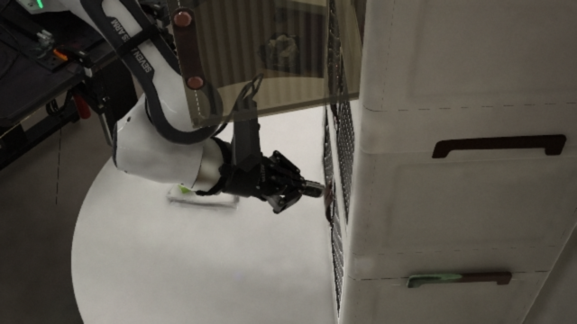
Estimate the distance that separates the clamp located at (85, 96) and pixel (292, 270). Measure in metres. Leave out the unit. 0.59
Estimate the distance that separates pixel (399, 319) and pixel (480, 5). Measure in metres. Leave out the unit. 0.58
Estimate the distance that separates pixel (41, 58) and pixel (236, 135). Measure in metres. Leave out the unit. 0.58
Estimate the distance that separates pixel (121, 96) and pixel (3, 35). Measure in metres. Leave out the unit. 0.29
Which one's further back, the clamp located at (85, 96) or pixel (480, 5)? clamp located at (85, 96)
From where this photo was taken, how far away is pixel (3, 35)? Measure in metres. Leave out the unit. 1.35
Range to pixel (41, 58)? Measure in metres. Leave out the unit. 1.29
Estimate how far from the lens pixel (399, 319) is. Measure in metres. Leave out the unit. 0.98
